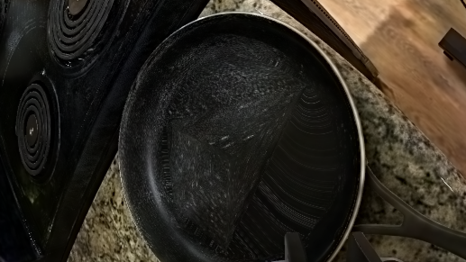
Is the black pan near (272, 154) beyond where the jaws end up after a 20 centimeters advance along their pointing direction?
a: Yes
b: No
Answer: b
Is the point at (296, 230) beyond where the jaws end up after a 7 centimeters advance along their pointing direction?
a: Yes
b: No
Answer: a
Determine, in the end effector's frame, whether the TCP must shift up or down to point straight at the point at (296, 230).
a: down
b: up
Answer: a
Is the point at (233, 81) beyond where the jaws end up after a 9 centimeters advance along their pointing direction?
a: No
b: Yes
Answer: b
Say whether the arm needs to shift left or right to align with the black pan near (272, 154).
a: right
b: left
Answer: b
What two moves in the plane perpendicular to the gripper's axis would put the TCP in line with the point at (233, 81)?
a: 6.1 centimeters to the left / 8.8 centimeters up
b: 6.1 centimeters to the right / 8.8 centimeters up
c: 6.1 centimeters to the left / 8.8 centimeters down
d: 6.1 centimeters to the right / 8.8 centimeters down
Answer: a
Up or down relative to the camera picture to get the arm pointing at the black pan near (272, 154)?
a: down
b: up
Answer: b
